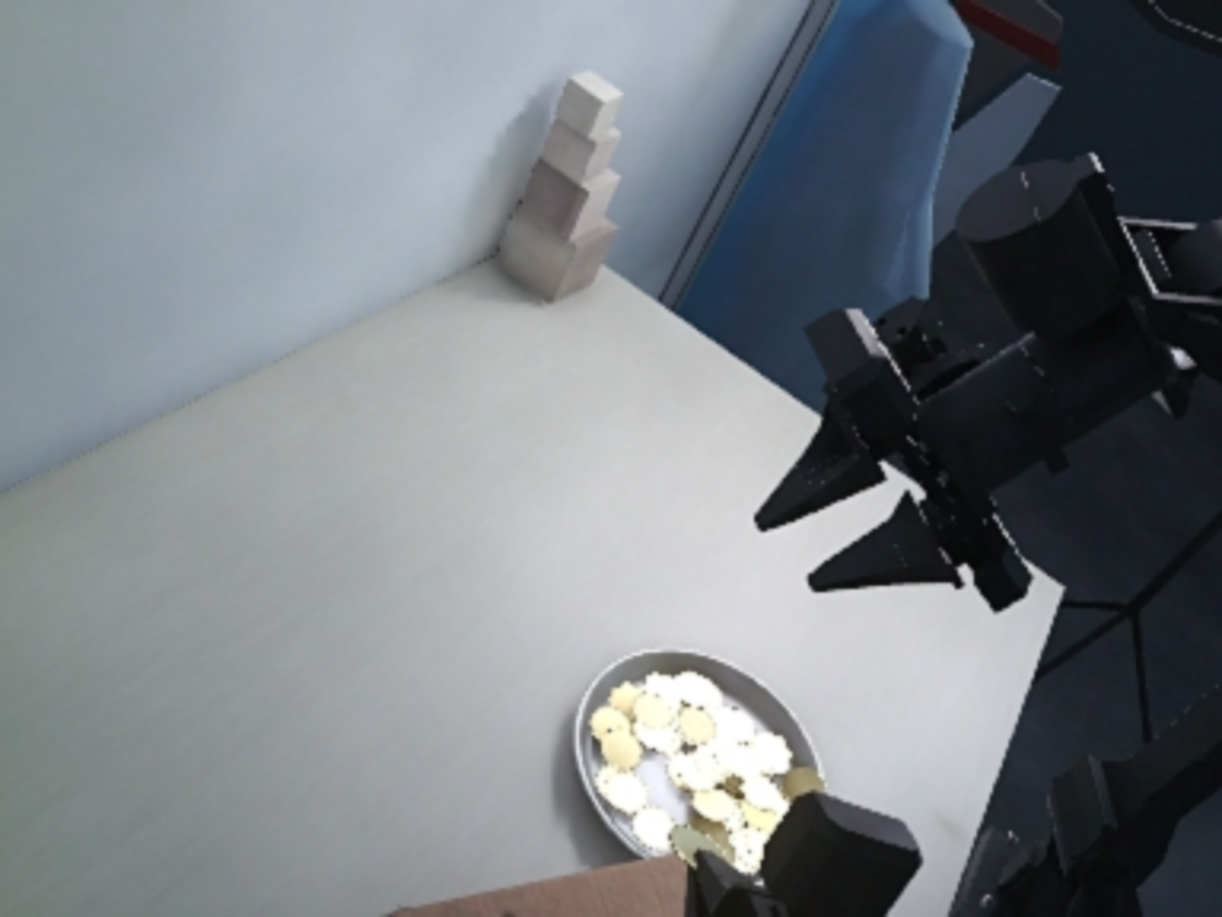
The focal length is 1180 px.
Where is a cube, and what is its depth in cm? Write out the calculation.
Location: (548, 269)
Edge pixels: (506, 228), (598, 271)
Size in the image = sqrt((598 - 506)**2 + (271 - 228)**2) = 102 px
True size ~ 10.6 cm
Distance = focal length * true size / size in the image = 1180 * 10.6 / 102 = 122.6 cm
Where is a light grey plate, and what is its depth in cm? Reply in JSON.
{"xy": [638, 673], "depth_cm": 91.1}
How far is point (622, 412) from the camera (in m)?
1.15
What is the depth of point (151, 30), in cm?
63.6
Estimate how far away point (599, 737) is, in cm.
84.9
